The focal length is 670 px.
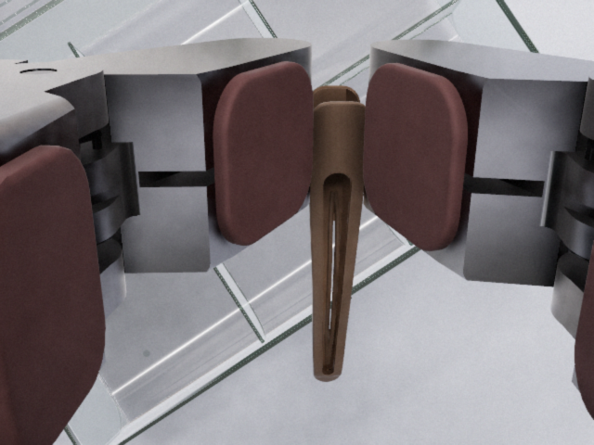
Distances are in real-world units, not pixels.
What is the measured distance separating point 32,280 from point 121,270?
4.0cm

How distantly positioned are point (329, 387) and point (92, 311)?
6.82 inches

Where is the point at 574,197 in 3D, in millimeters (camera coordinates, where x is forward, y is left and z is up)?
(94, -39, 4)

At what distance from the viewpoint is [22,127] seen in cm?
6.7

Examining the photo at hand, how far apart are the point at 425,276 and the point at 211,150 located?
0.151 metres

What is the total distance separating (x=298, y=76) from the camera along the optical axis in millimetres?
122

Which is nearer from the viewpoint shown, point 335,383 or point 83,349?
point 83,349

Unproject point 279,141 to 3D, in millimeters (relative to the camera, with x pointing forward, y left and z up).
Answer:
(120, 3, 15)

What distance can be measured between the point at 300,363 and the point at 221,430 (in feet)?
0.121

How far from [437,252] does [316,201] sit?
4.1 cm

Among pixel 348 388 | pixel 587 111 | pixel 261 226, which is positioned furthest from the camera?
pixel 348 388

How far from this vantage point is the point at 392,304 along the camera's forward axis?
24.1 cm

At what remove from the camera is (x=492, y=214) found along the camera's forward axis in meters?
0.105

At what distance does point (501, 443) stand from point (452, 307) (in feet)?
0.170

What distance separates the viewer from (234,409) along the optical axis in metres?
0.240

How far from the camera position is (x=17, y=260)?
0.200 ft

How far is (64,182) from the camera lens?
69 millimetres

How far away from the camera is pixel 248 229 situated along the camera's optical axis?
0.116 meters

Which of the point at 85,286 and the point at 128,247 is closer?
the point at 85,286

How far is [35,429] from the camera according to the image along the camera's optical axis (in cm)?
6.6

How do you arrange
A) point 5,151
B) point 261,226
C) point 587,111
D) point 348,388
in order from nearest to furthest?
point 5,151 < point 587,111 < point 261,226 < point 348,388

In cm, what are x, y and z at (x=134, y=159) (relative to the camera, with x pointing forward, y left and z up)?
(10.4, 2.5, 1.0)

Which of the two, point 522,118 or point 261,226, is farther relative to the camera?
point 261,226
